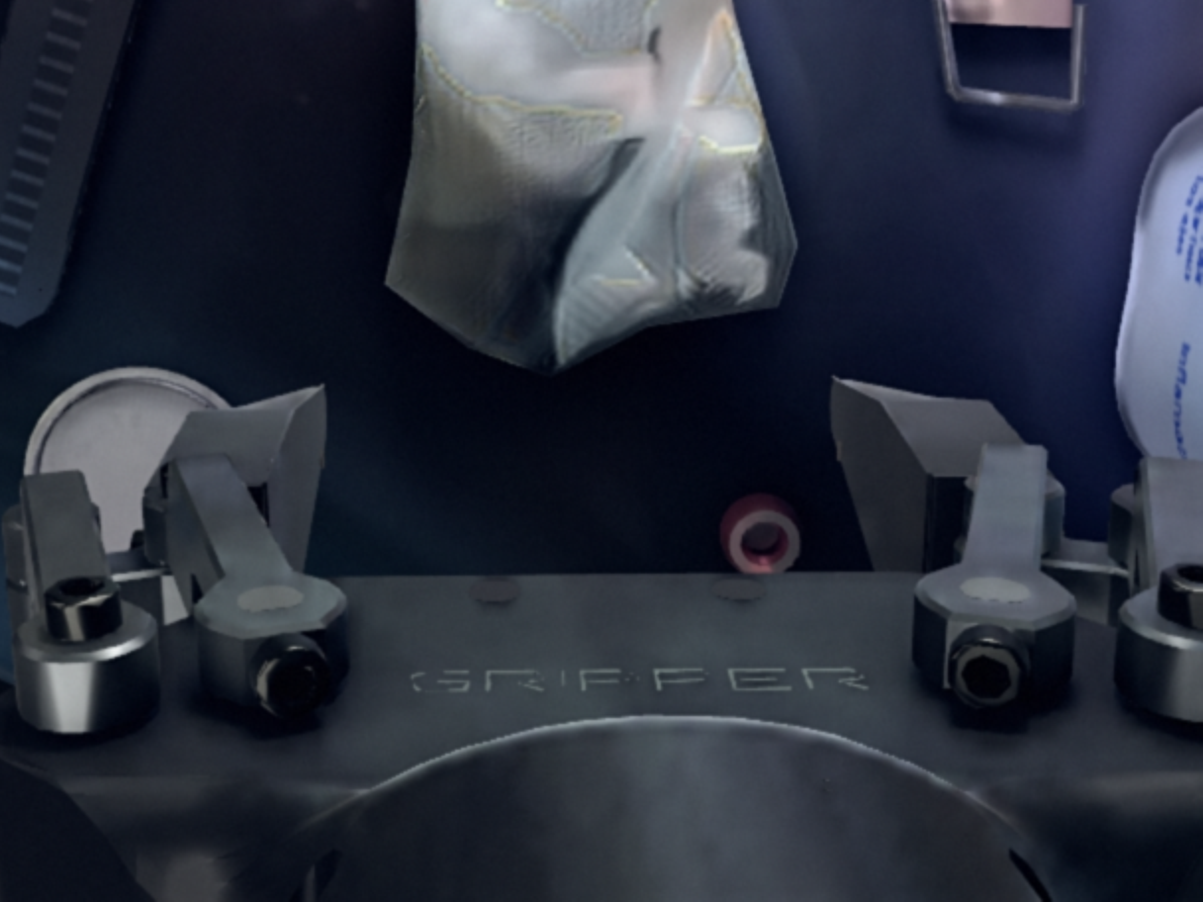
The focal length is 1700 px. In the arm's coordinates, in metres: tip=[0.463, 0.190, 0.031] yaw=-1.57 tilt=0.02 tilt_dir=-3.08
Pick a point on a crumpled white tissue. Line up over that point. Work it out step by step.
Crumpled white tissue: at (525, 137)
Going straight down, the gripper lands at: (557, 291)
Offset right in the picture ≈ -0.006 m
Offset up in the picture ≈ 0.027 m
Picture right, in the arm's axes = (cos(yaw), sin(yaw)) = (cos(-1.57), sin(-1.57)) = (0.001, -1.000)
Picture up, in the arm's axes = (-sin(yaw), cos(yaw)) = (1.000, 0.001)
Move = offset right * picture right + offset up * picture up = -0.006 * (0.001, -1.000) + 0.027 * (1.000, 0.001) = (0.027, 0.006) m
New position = tip + move = (0.463, 0.190) + (0.027, 0.006) = (0.490, 0.196) m
Distance to move = sqrt(0.027^2 + 0.006^2) = 0.028 m
Lined up before the move (within 0.02 m)? 0.028 >= 0.02, so no
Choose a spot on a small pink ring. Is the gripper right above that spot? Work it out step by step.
Small pink ring: at (766, 523)
Going straight down, the gripper lands at: (557, 291)
Offset right in the picture ≈ 0.039 m
Offset up in the picture ≈ -0.047 m
Picture right, in the arm's axes = (cos(yaw), sin(yaw)) = (cos(-1.57), sin(-1.57)) = (0.001, -1.000)
Picture up, in the arm's axes = (-sin(yaw), cos(yaw)) = (1.000, 0.001)
Move = offset right * picture right + offset up * picture up = 0.039 * (0.001, -1.000) + (-0.047) * (1.000, 0.001) = (-0.047, -0.039) m
New position = tip + move = (0.463, 0.190) + (-0.047, -0.039) = (0.416, 0.151) m
Distance to move = sqrt((-0.047)^2 + (-0.039)^2) = 0.061 m
Lined up (within 0.02 m)? 0.061 >= 0.02, so no
